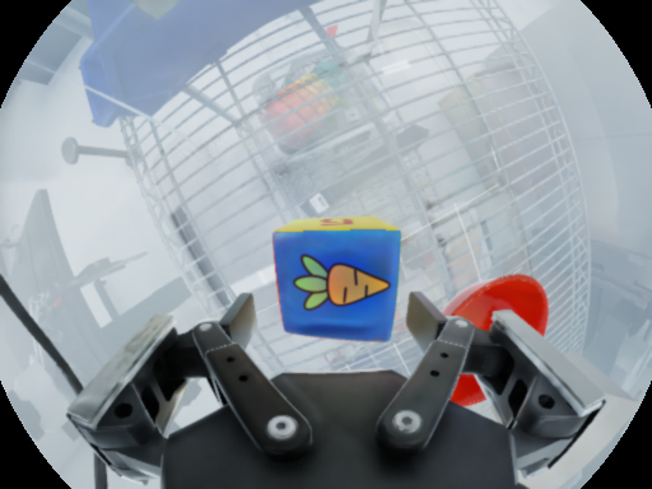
Q1. Ranking the surface at (467, 334) and the colourful toy cube at (322, 301) by distance from the camera, which comes out farther?
A1. The more distant is the colourful toy cube at (322, 301).

Q2. Report the depth value at the surface at (331, 259). Give it in centimetres. A rough figure will do.
A2. The camera is 14 cm from the surface at (331, 259).

Q3. What's the camera depth reading for the surface at (411, 408)? Give it in centimetres. A rough figure will do.
A3. Looks like 4 cm.

Q4. how about the surface at (149, 395), is it farther than 4 cm from the camera
Yes or no?
A4. yes

Q5. Depth estimate for the surface at (340, 238), please. Give it in centimetres. A rough figure will do.
A5. Depth: 14 cm.

Q6. Distance to the surface at (378, 340) exceeds distance to the surface at (331, 466) by how much? Give it in centimetres. A rough figure will do.
A6. Roughly 12 cm.

